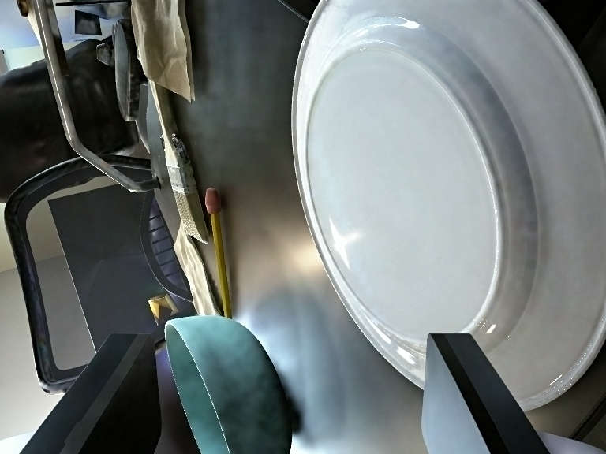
[INFO] more distant of the spot at pixel (508,448) / the beige rectangular sheet near (187,262): beige rectangular sheet near (187,262)
[INFO] measured depth of the teal bowl near (241,387) (metres): 0.397
[INFO] depth reading for the yellow writing implement near (213,203) (metres): 0.448
[INFO] the beige crumpled sheet near (162,62)/the paintbrush near (175,167) closer to camera: beige crumpled sheet
[INFO] point-to-point distance the spot at pixel (464,385)–the paintbrush near (175,167) (metres): 0.471
[INFO] the spot at pixel (410,79) depth from viewpoint (metres): 0.181
